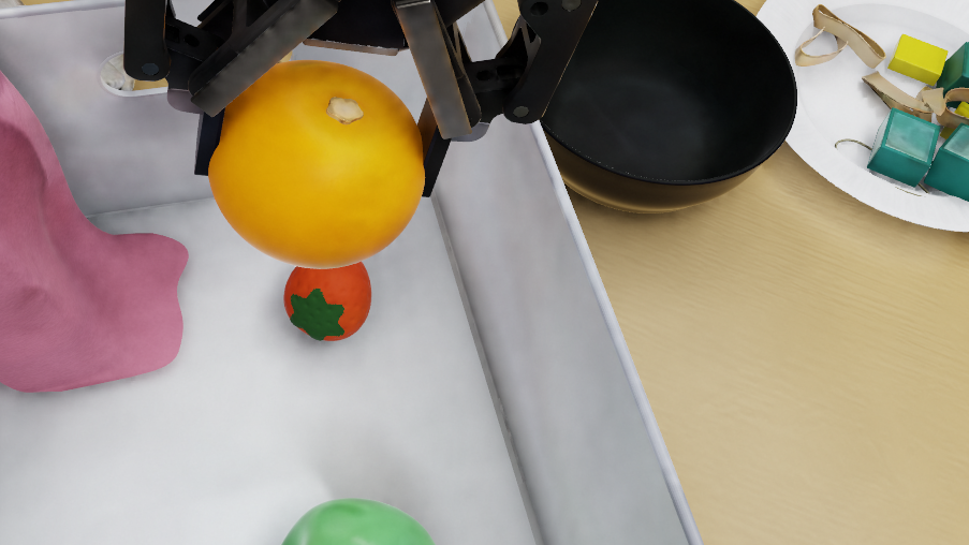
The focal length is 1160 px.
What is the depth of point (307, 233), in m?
0.38
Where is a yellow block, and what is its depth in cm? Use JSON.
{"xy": [907, 63], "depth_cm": 78.3}
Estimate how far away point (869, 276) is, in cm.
68.6
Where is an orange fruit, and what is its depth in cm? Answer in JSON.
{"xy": [360, 164], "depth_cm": 38.1}
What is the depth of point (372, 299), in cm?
64.4
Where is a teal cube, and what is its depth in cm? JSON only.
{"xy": [903, 157], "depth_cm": 71.5}
